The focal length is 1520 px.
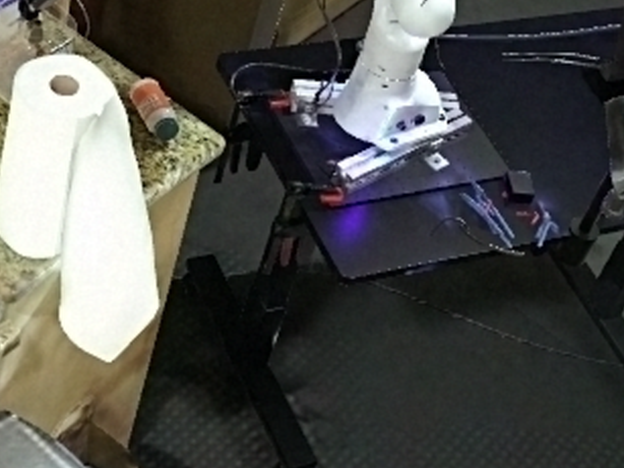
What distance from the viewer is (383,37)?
8.823ft

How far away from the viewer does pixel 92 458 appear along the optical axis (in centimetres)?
292.8

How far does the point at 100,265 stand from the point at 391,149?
80.6 cm

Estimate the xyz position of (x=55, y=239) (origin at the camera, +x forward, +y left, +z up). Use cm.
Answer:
(222.1, 37.2, -0.7)

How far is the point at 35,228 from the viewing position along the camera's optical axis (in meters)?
2.19

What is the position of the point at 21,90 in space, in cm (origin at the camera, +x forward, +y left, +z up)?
(206.1, 39.1, 19.3)

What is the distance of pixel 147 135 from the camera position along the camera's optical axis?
2.47 meters

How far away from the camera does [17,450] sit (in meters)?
2.37

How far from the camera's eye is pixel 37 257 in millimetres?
2239

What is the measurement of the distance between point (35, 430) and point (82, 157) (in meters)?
0.53

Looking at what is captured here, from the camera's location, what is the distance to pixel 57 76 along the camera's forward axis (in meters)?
2.10

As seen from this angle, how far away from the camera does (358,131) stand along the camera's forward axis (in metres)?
2.82

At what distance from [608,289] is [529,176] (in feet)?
2.67

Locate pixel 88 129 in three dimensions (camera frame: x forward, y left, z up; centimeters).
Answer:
(208.2, 30.4, 14.3)

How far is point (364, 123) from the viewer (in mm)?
2808

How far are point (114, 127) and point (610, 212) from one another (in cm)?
75.1

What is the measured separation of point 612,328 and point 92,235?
1854 millimetres
